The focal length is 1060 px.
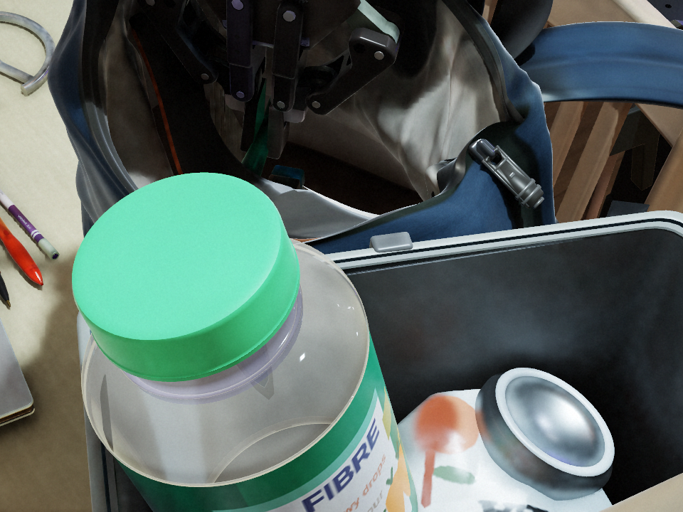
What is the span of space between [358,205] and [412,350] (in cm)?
30.4

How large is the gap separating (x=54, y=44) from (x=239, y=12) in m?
0.54

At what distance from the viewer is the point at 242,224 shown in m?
0.27

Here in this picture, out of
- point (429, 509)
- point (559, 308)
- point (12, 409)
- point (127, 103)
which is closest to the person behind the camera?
point (429, 509)

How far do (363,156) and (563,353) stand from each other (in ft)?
0.89

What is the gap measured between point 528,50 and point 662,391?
17.9 centimetres

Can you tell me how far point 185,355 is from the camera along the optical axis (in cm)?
25.9

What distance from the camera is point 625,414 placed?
0.44m

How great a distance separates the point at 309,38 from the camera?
501mm

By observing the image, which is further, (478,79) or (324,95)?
(324,95)

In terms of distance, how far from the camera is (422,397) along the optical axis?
0.43 metres

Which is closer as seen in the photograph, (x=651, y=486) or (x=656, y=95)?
(x=651, y=486)

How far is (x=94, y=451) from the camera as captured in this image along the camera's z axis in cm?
30.6

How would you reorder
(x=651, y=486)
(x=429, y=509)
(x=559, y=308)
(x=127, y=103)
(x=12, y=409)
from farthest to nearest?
(x=12, y=409)
(x=127, y=103)
(x=651, y=486)
(x=559, y=308)
(x=429, y=509)

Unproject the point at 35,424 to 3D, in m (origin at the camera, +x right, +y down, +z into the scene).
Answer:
(-0.210, 0.116, 0.723)

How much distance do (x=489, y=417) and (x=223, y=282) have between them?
0.16 metres

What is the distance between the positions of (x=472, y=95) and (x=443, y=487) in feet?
0.59

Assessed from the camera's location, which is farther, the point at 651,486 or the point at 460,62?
the point at 460,62

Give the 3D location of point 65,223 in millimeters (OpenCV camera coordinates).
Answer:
(-222, -26, 844)

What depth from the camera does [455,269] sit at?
0.37 metres

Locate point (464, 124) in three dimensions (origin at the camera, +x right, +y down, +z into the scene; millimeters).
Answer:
(54, -57, 465)

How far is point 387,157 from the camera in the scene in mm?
635

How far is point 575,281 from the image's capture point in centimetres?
39.3
